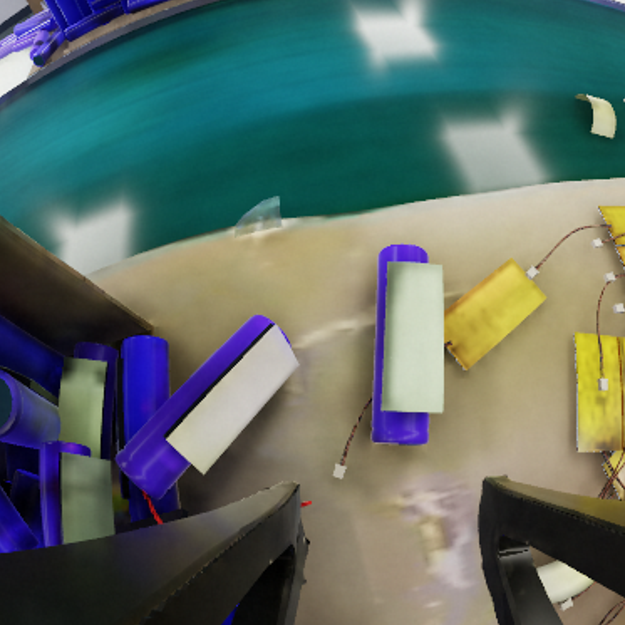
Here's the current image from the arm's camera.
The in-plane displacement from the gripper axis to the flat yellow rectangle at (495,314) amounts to 1.8 in to the right and 1.4 in up.
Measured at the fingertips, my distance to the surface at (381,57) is 10.0 in.
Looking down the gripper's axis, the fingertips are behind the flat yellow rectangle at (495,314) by 2.8 in.
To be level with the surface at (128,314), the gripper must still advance 2.2 in.
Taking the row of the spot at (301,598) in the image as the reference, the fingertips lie above it.
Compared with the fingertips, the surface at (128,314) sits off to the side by 3.6 in to the left.
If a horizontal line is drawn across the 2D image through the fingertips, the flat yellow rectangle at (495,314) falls above it.
